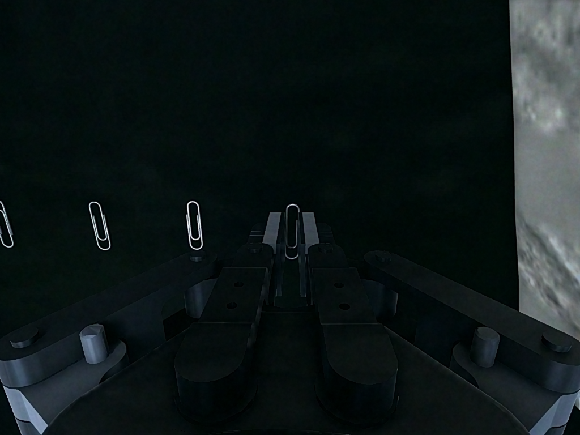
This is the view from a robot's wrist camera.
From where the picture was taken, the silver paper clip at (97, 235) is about 18.4 cm away.
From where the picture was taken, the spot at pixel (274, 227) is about 13.7 cm away.
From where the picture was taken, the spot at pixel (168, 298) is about 9.7 cm away.
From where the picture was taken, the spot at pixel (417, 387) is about 6.4 cm away.
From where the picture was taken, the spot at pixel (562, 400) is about 7.0 cm away.
